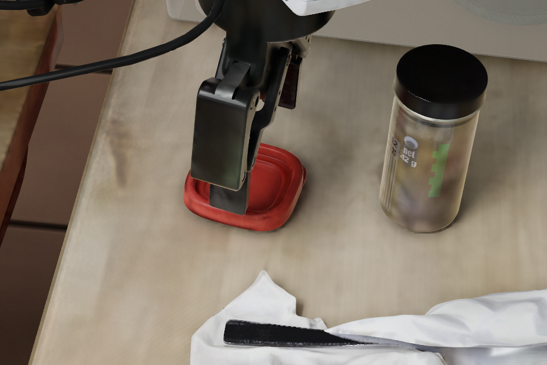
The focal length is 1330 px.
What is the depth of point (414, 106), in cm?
71.3
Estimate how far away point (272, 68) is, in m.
0.70
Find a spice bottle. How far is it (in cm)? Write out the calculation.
Position in the image: (441, 151)
Endpoints: (385, 152), (468, 165)
Size in the image = sqrt((468 - 385)^2 + (165 - 152)^2) = 84 px
True size ≈ 4.7 cm
Distance = focal length * true size / size in the image = 1330 * 4.7 / 84 = 74.4 cm
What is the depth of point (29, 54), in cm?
95.7
